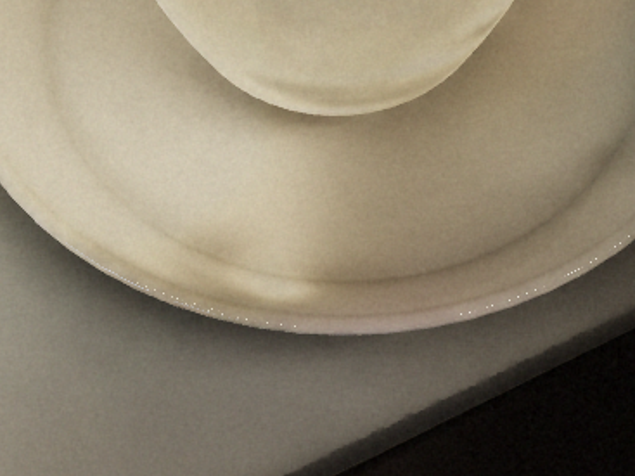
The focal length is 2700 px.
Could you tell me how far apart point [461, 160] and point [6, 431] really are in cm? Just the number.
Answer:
7.5
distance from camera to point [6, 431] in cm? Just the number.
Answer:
36.7
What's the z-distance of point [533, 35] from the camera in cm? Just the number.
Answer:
39.5
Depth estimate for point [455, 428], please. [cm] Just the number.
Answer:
35.3
